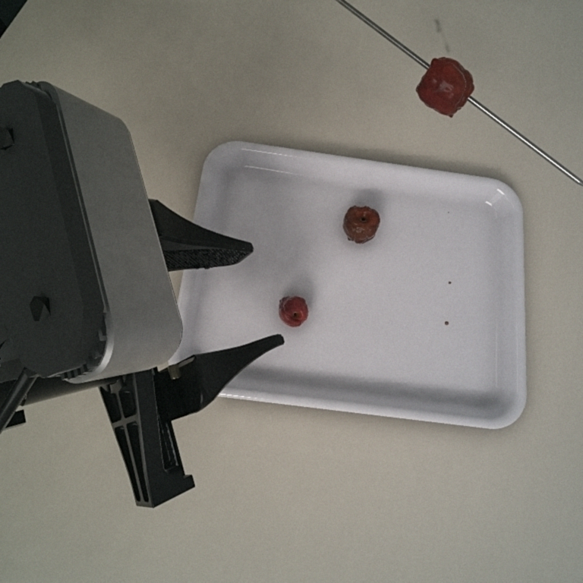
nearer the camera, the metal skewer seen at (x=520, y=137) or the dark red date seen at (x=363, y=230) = the metal skewer
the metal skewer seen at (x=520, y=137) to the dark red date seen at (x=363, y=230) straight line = 0.11 meters
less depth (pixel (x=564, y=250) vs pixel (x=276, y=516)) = pixel (x=276, y=516)
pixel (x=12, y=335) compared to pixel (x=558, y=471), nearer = pixel (x=12, y=335)
